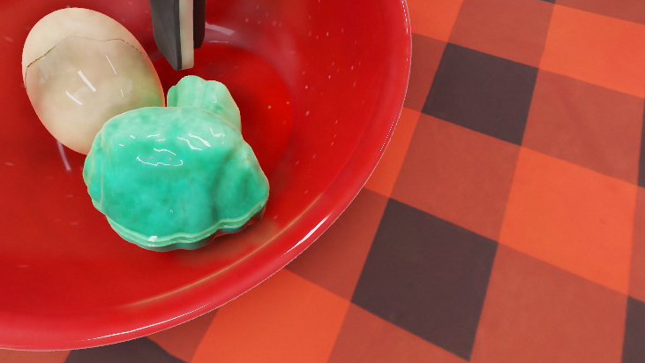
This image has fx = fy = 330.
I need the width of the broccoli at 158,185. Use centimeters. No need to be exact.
5 cm

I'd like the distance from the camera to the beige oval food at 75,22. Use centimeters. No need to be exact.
12 cm

